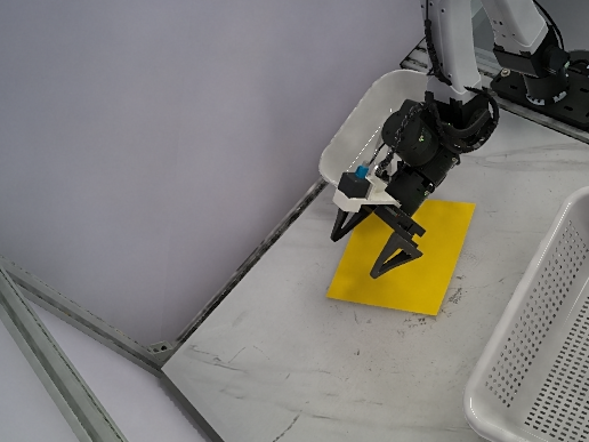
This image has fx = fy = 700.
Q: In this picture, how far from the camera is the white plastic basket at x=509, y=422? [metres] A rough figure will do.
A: 0.9 m
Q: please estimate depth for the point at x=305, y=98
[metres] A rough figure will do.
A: 1.3 m
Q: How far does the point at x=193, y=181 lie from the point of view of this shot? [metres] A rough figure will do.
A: 1.2 m
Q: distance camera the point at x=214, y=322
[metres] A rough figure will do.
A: 1.2 m
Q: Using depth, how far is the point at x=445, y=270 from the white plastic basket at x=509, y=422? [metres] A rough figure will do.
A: 0.3 m
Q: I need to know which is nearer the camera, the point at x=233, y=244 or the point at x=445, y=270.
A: The point at x=445, y=270
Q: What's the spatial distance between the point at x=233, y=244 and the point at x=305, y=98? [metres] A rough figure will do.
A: 0.3 m
